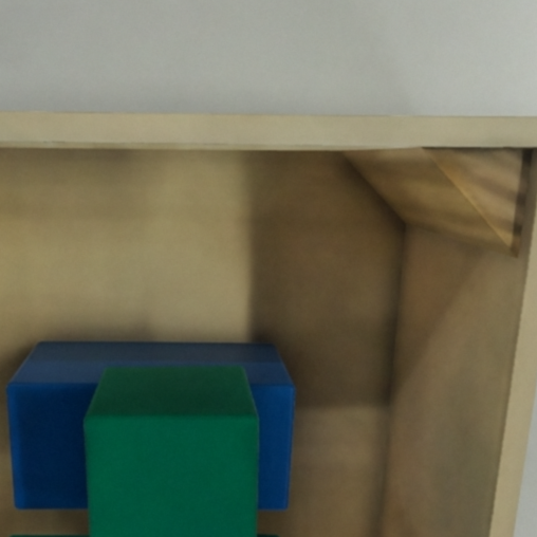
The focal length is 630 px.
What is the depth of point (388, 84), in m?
0.15
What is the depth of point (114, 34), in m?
0.15
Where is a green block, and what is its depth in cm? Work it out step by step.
Location: (147, 433)
Opposite edges: (86, 470), (257, 470)
Size in pixels = 257 − 86 = 171 px
Physical size ≈ 2.8 cm
Distance from the camera = focal length × physical size ÷ size in pixels = 630 × 2.8 ÷ 171 = 10.3 cm
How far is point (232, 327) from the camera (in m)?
0.16
